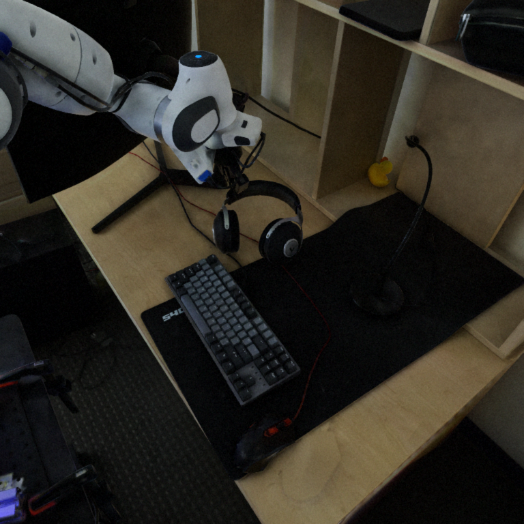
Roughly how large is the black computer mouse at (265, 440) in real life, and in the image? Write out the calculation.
Real size ≈ 12.1 cm
Opposite edges: (235, 467), (289, 419)
Size in the image = √((289 − 235)² + (467 − 419)²) = 72 px
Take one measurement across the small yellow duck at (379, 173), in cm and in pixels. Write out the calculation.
Real size ≈ 7.5 cm
Opposite edges: (370, 180), (392, 166)
Size in the image = √((392 − 370)² + (180 − 166)²) = 26 px
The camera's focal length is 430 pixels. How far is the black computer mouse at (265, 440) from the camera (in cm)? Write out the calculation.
Distance = focal length × real size / size in the image = 430 × 12.1 / 72 = 72.3 cm
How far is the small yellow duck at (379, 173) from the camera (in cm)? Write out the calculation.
Distance = focal length × real size / size in the image = 430 × 7.5 / 26 = 124.0 cm
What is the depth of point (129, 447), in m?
1.472
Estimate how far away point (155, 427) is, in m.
1.521
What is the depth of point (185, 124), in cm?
73.7
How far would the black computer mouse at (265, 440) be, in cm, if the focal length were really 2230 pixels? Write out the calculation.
Distance = focal length × real size / size in the image = 2230 × 12.1 / 72 = 374.8 cm
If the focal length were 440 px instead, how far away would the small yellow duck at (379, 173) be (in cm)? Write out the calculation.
Distance = focal length × real size / size in the image = 440 × 7.5 / 26 = 126.9 cm
